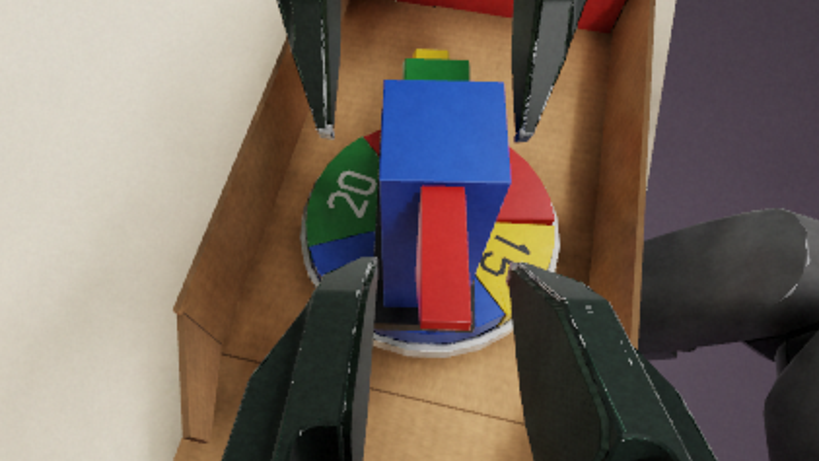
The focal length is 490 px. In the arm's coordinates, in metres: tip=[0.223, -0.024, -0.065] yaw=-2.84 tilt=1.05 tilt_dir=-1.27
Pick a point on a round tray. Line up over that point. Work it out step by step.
Round tray: at (463, 343)
Going straight down, the gripper lands at: (436, 292)
Error right in the picture: about 0.018 m
Error up in the picture: about 0.012 m, ignoring height (the point only appears below the landing spot because of the viewpoint)
Picture right, in the arm's axes = (cos(yaw), sin(yaw)) = (cos(-2.84), sin(-2.84)) = (-0.955, -0.297)
Picture up, in the arm's axes = (-sin(yaw), cos(yaw)) = (0.297, -0.955)
Move = error right * picture right + error up * picture up = 0.018 * (-0.955, -0.297) + 0.012 * (0.297, -0.955) = (-0.014, -0.017) m
Target = tip + move = (0.223, -0.024) + (-0.014, -0.017) = (0.209, -0.041) m
Length of the move = sqrt((-0.014)^2 + (-0.017)^2) = 0.022 m
Lined up to begin with (within 0.02 m)? 0.022 >= 0.02, so no
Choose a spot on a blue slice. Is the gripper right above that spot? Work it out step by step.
Blue slice: at (487, 316)
Going straight down, the gripper lands at: (436, 292)
Error right in the picture: about 0.027 m
Error up in the picture: about 0.020 m, ignoring height (the point only appears below the landing spot because of the viewpoint)
Picture right, in the arm's axes = (cos(yaw), sin(yaw)) = (cos(-2.84), sin(-2.84)) = (-0.955, -0.297)
Picture up, in the arm's axes = (-sin(yaw), cos(yaw)) = (0.297, -0.955)
Move = error right * picture right + error up * picture up = 0.027 * (-0.955, -0.297) + 0.020 * (0.297, -0.955) = (-0.020, -0.027) m
Target = tip + move = (0.223, -0.024) + (-0.020, -0.027) = (0.203, -0.051) m
Length of the move = sqrt((-0.020)^2 + (-0.027)^2) = 0.034 m
Lined up (within 0.02 m)? 0.034 >= 0.02, so no
